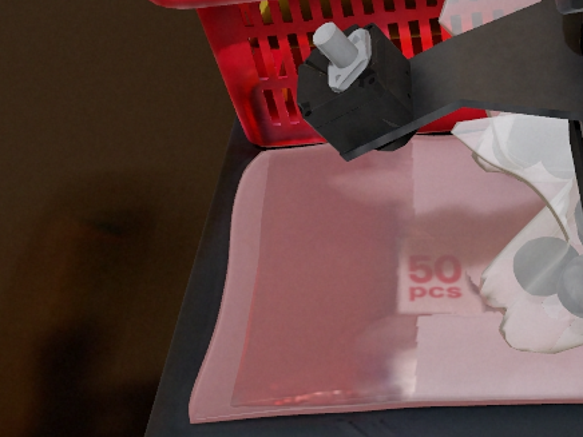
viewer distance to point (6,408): 59 centimeters
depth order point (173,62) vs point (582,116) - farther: point (173,62)
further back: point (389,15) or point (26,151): point (26,151)
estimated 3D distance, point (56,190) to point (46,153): 5 centimeters
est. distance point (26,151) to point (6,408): 23 centimeters
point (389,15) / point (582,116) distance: 18 centimeters
